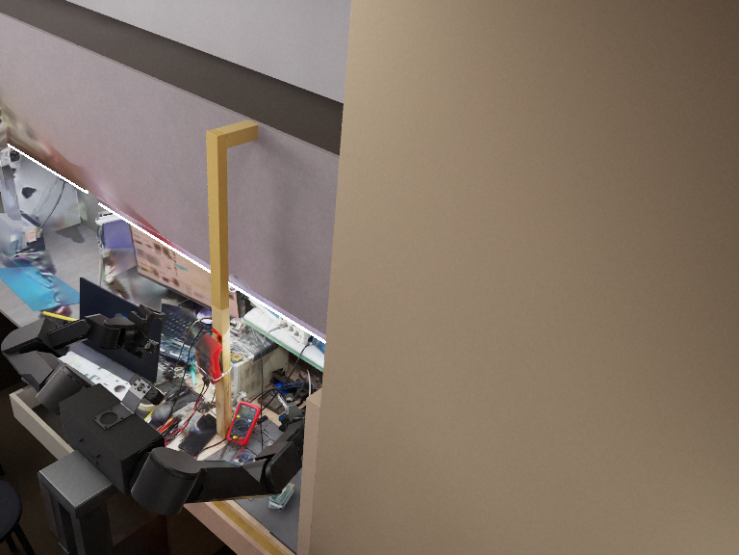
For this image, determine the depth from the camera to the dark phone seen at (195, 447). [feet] 7.4 feet
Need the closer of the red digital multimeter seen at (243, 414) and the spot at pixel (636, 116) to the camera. the spot at pixel (636, 116)
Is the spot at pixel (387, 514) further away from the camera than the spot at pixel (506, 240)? yes
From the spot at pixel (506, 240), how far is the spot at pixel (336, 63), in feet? 3.9 feet
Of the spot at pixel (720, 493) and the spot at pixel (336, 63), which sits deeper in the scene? the spot at pixel (336, 63)
